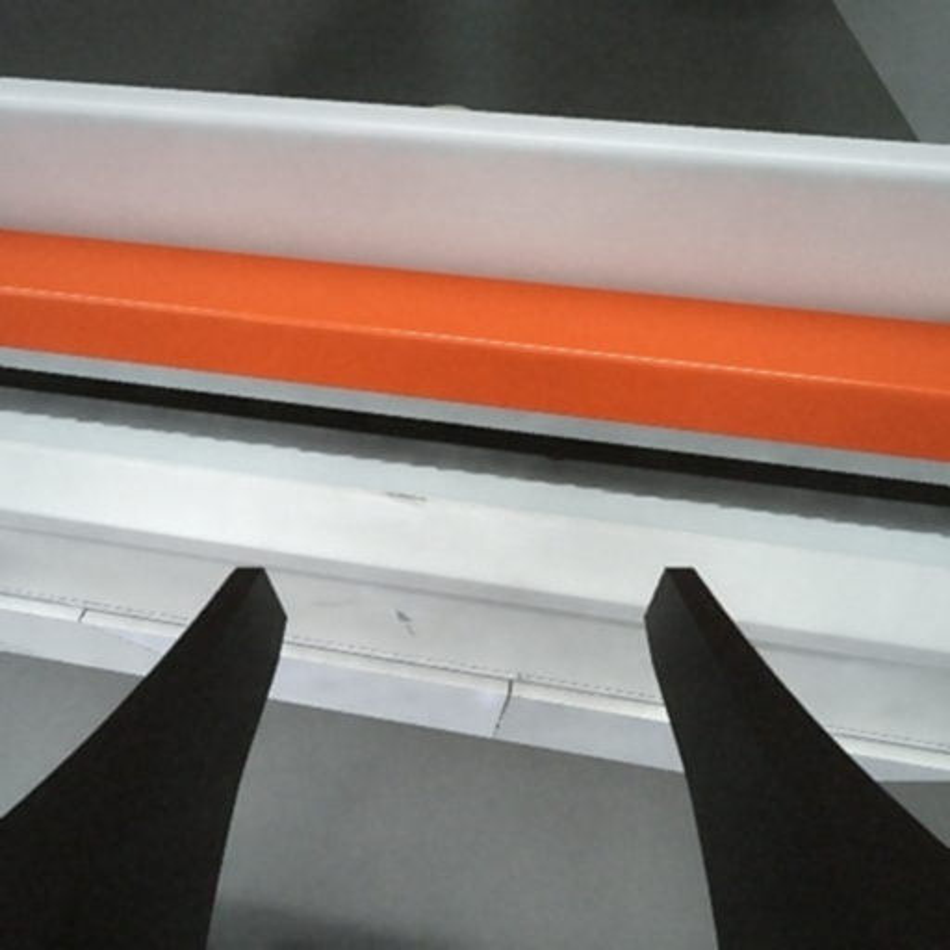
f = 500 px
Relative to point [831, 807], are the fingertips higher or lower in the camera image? The fingertips are higher in the camera image.
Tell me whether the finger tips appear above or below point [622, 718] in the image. The finger tips appear above point [622, 718] in the image.
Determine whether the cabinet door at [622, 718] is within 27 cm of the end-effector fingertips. no
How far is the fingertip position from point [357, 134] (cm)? The distance from the fingertips to point [357, 134] is 10.3 cm.
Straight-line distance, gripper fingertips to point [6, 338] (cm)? The gap from the gripper tips to point [6, 338] is around 15.0 cm.
